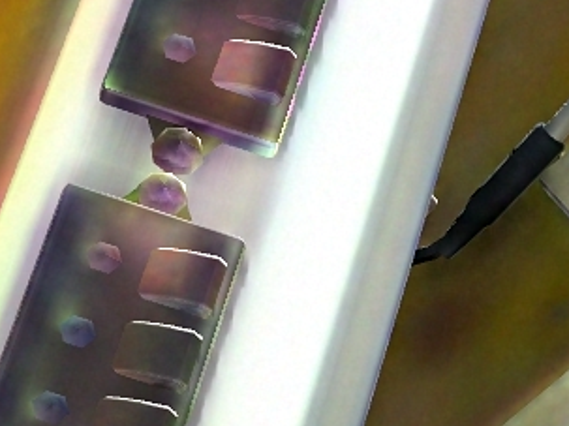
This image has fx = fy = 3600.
Q1. What depth does the camera see the spot at pixel (250, 55) at?
[A] 0.51 meters
[B] 0.94 meters
A1. [A]

Q2. What depth does the camera see the spot at pixel (6, 34) at?
[A] 1.62 meters
[B] 0.93 meters
[C] 0.30 meters
[D] 0.53 meters
A2. [D]

Q3. How far does the spot at pixel (115, 363) lie from the point of view of this shot?
[A] 0.48 meters
[B] 0.82 meters
[C] 0.28 meters
A3. [A]

Q4. Work out how far the spot at pixel (115, 363) is from the spot at pixel (6, 34).
[A] 0.12 meters
[B] 0.04 meters
[C] 0.07 meters
[D] 0.02 meters
A4. [C]

